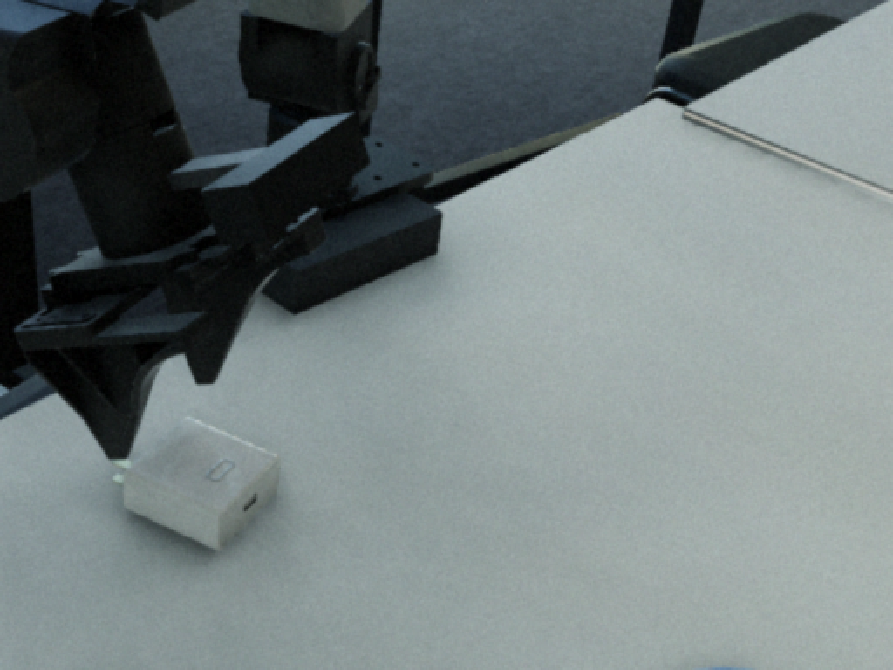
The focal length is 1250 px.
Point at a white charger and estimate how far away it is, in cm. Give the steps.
Position in the image: (173, 475)
Endpoints: (143, 454), (261, 509)
Size in pixels = √((261 − 143)² + (509 − 454)²) = 130 px
Actual size ≈ 6.9 cm
Distance from the camera = focal length × actual size / size in pixels = 1250 × 6.9 / 130 = 66.3 cm
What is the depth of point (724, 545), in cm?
70.2
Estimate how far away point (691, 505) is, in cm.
72.8
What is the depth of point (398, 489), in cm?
70.7
